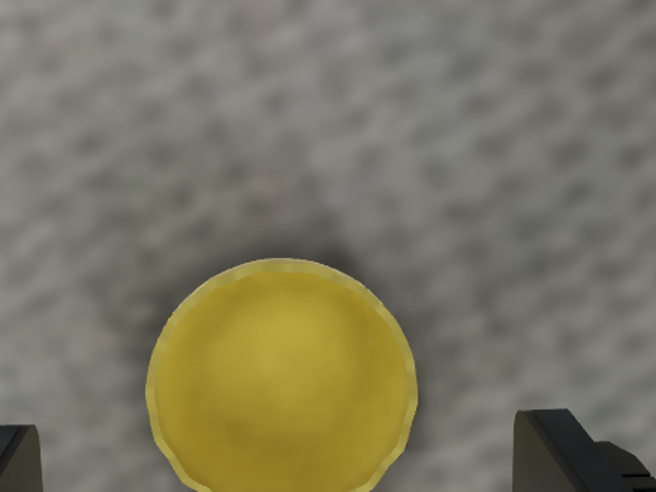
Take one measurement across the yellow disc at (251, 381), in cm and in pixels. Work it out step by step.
True size ≈ 4.7 cm
Endpoints: (151, 356), (411, 421)
Size in the image = √((411 − 151)² + (421 − 356)²) = 268 px
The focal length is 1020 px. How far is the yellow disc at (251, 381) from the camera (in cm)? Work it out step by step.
Depth = focal length × true size ÷ size in the image = 1020 × 4.7 ÷ 268 = 17.9 cm
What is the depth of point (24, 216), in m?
0.19
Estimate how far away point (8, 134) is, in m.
0.19
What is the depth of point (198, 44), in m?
0.18
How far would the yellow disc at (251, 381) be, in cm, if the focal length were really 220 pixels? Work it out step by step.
Depth = focal length × true size ÷ size in the image = 220 × 4.7 ÷ 268 = 3.9 cm
